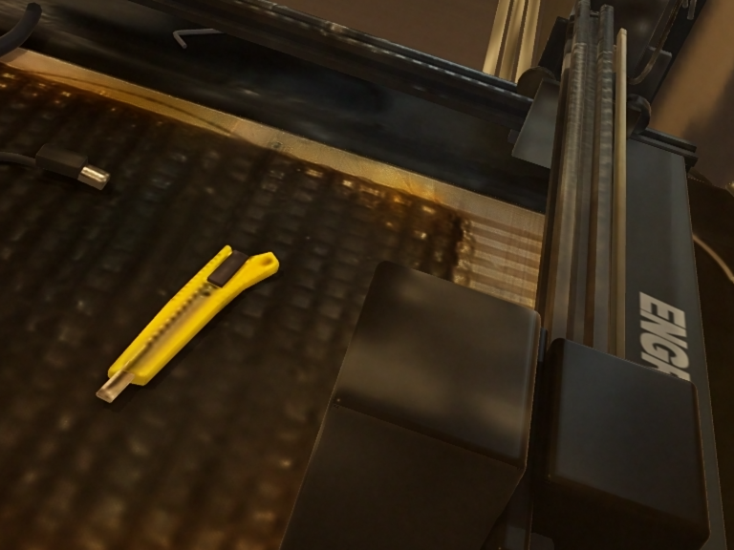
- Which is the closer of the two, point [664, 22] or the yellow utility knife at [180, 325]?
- the yellow utility knife at [180, 325]
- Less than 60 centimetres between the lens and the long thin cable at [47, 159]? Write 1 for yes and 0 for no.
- 1
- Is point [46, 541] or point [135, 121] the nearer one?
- point [46, 541]
